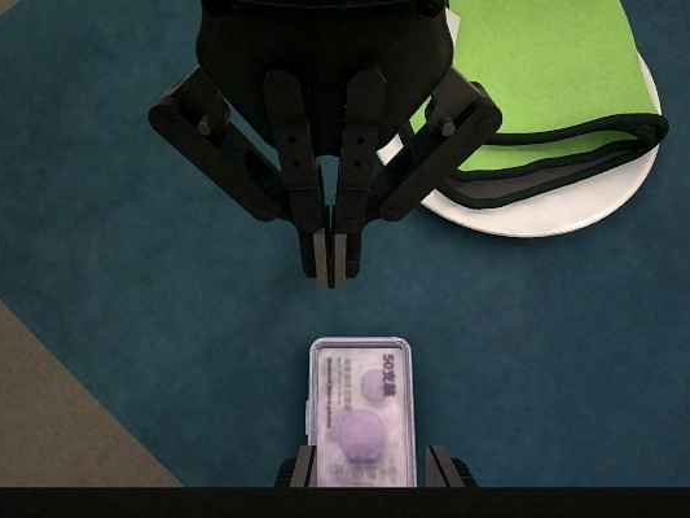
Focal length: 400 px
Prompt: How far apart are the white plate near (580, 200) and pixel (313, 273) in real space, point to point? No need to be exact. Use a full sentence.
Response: The vector from the white plate near (580, 200) to pixel (313, 273) has a length of 0.19 meters.

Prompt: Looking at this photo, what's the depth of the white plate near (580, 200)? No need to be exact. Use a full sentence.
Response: From the lens, the white plate near (580, 200) is about 0.26 meters away.

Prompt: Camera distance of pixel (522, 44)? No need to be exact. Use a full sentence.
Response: The range from the camera to pixel (522, 44) is 0.28 meters.

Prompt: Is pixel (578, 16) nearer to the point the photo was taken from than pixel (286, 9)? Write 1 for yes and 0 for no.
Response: 0

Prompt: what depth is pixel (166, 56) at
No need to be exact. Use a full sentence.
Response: Pixel (166, 56) sits 0.31 meters from the camera.

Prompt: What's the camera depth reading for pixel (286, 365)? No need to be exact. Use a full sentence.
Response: Measured from the camera, pixel (286, 365) is 0.25 meters away.

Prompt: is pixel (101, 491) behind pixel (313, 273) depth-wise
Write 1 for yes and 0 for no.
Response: 0

